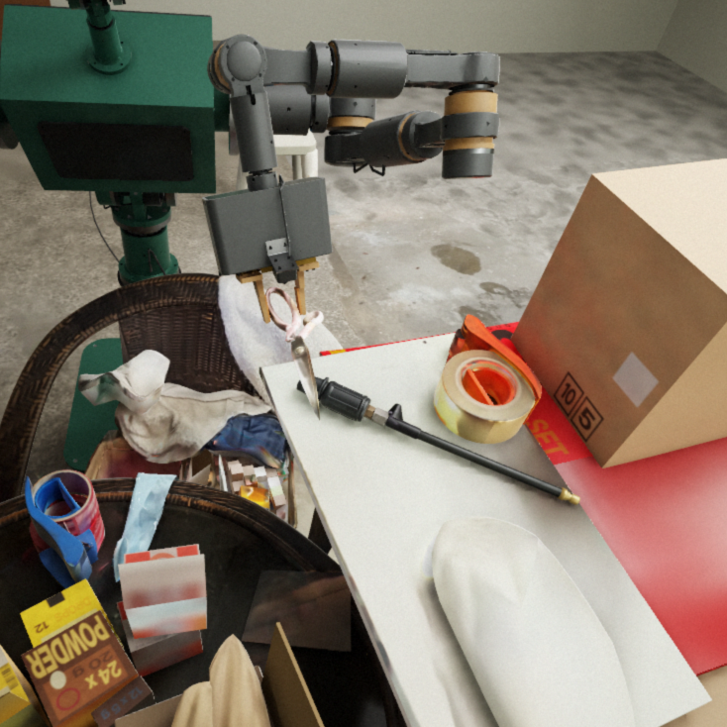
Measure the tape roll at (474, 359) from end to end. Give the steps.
True size ≈ 14.2 cm
Edges: (443, 424), (513, 351)
Size in the image = √((513 - 443)² + (424 - 351)²) = 101 px
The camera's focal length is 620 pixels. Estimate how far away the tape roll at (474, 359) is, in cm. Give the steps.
Distance = focal length · true size / size in the image = 620 · 14.2 / 101 = 87.2 cm
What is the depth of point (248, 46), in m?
0.656
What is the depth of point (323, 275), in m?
2.612
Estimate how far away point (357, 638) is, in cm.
87.7
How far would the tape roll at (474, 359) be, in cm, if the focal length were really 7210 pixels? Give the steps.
Distance = focal length · true size / size in the image = 7210 · 14.2 / 101 = 1013.7 cm
